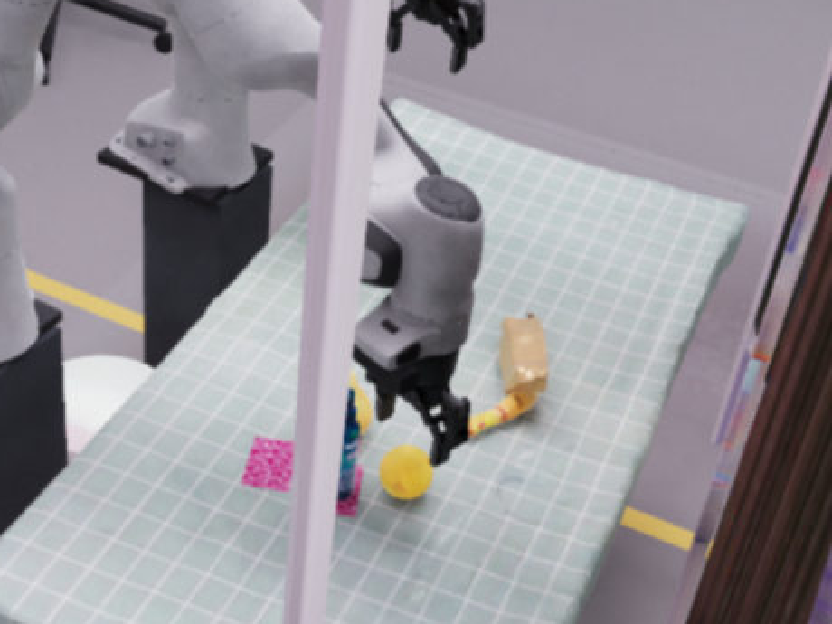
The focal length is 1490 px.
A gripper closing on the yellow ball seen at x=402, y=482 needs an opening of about 0.06 m.
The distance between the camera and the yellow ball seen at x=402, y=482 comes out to 1.72 m.
